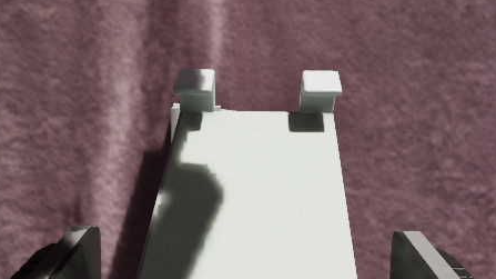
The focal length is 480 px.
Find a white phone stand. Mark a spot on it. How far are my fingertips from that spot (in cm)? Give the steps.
Where the fingertips would meet: at (246, 250), depth ≈ 14.6 cm
White phone stand: at (249, 213), depth ≈ 15.0 cm
Forward = object depth - fingertip depth = 15.0 - 14.6 = 0.4 cm
Right of the fingertips ≈ 0.1 cm
Down from the fingertips ≈ -1.0 cm
Distance = √(forward² + right² + down²) = √(0.4² + 0.1² + (-1.0)²) = 1.1 cm
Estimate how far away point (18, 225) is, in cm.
21.7
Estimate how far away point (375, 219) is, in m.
0.217
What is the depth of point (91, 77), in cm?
20.9
